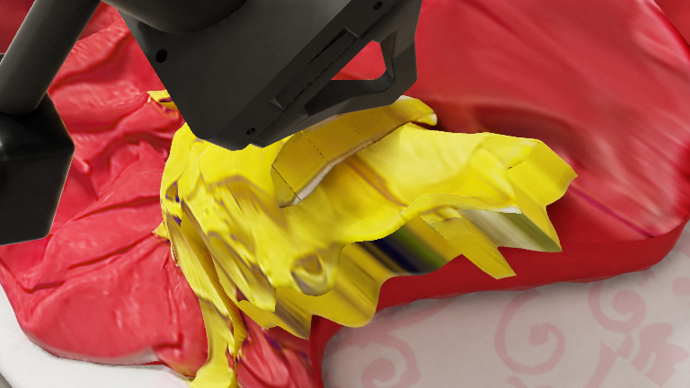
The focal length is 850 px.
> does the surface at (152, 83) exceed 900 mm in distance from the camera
nope
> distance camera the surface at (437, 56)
375 mm
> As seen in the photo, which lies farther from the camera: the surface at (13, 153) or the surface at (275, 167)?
the surface at (275, 167)
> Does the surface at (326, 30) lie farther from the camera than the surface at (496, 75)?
nope
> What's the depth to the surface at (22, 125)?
230 mm
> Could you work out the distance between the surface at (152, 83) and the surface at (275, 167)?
144 mm
